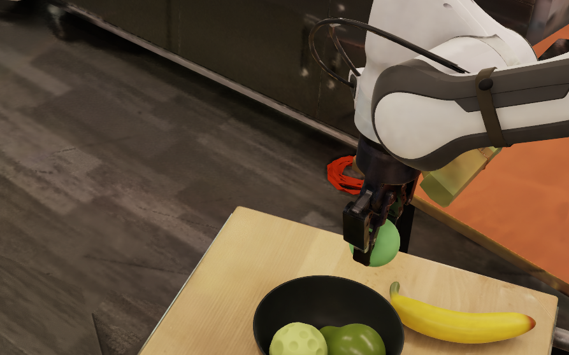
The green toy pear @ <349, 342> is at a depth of 1.02 m.
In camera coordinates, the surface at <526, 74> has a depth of 0.72 m.
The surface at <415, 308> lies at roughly 1.11 m from the camera.
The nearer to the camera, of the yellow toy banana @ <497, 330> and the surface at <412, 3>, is the surface at <412, 3>.
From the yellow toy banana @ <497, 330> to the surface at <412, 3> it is 0.44 m.
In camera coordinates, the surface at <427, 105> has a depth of 0.78 m.
